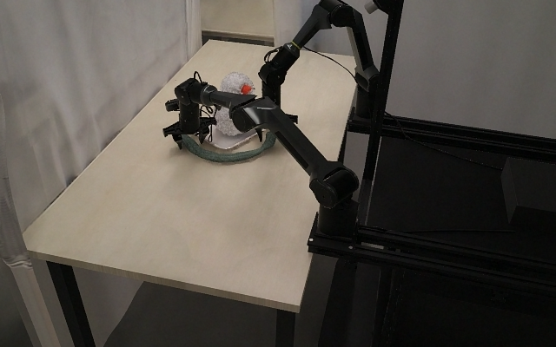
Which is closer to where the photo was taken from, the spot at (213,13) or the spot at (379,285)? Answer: That would be the spot at (379,285).
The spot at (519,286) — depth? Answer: 113 cm or so.
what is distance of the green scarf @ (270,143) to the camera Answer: 158 cm or so.
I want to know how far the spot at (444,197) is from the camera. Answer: The depth is 141 cm.
